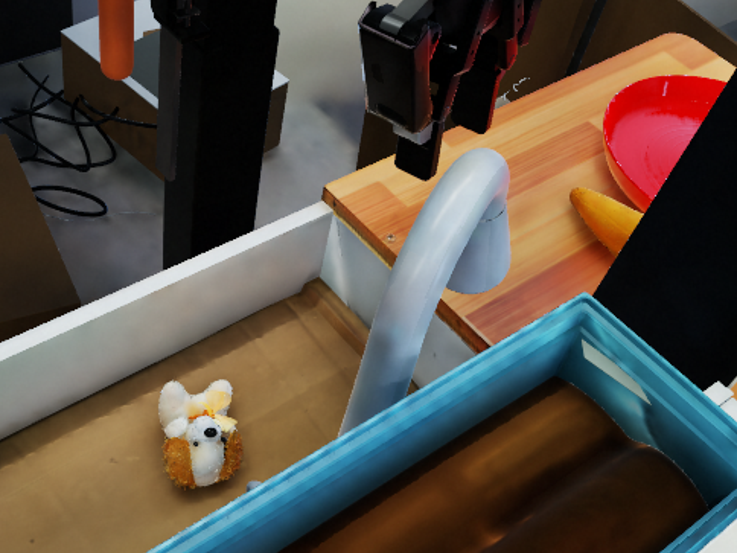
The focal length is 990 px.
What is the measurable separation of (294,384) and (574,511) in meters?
0.336

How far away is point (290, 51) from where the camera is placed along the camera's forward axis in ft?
5.707

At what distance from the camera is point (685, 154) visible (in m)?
0.441

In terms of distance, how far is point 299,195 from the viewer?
4.905 ft

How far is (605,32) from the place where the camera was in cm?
144.6

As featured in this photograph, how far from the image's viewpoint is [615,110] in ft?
2.496

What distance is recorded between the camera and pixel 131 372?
0.637 meters

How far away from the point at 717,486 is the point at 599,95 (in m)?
0.473

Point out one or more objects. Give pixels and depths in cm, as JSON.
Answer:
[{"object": "small plush dog", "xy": [192, 428], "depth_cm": 58.9}, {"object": "grey faucet", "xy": [462, 227], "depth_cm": 34.7}]

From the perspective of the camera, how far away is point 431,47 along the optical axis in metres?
0.432

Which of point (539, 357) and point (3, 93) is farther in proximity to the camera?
point (3, 93)

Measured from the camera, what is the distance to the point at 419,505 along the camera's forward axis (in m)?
0.350

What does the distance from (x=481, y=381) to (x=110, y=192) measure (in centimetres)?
114.2

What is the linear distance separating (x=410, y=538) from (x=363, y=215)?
339mm

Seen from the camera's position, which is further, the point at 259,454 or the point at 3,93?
the point at 3,93

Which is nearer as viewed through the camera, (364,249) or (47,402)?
(47,402)

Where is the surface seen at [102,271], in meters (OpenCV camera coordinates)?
(-0.357, -0.006, 1.319)

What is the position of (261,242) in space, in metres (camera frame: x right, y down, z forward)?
(-0.069, -0.021, 0.637)
